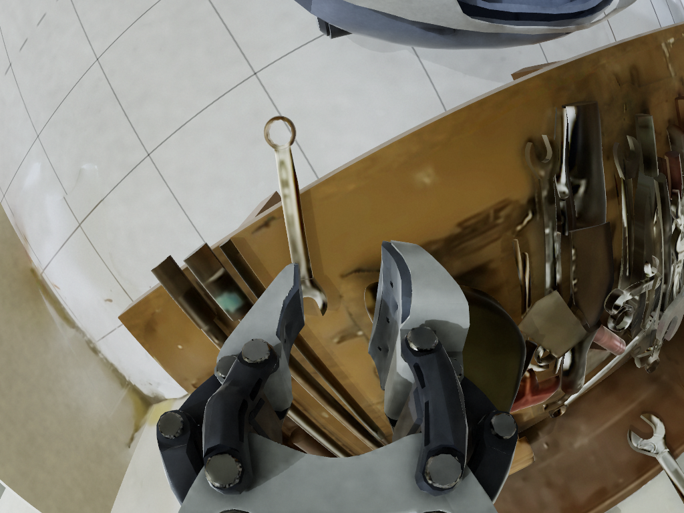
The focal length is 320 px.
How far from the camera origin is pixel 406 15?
0.268 m

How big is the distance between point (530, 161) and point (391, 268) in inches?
5.81

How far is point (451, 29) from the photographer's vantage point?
0.310 m

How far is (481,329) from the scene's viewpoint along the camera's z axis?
190 millimetres

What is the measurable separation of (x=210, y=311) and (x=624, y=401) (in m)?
0.462

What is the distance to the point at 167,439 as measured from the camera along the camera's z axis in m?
0.064

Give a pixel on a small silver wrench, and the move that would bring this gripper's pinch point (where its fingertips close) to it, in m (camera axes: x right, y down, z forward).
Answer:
(281, 155), offset (-0.032, -0.062, 0.041)

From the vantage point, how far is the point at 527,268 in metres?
0.205

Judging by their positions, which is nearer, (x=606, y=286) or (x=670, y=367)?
(x=606, y=286)

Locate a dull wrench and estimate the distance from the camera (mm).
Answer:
[548,165], 172 mm

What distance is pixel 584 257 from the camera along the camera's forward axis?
18.3 centimetres

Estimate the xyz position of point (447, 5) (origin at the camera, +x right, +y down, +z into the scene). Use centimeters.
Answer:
(10.8, -25.5, 23.7)

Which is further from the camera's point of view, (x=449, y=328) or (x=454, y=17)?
(x=454, y=17)

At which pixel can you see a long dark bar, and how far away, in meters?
[302,347], 0.218 meters

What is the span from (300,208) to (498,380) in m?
0.177

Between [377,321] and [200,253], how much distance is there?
120mm

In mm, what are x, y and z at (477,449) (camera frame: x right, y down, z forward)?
(34, 49, 64)

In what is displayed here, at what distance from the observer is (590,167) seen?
0.158 m

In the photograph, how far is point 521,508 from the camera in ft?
0.764

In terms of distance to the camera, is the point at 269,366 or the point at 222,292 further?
the point at 222,292
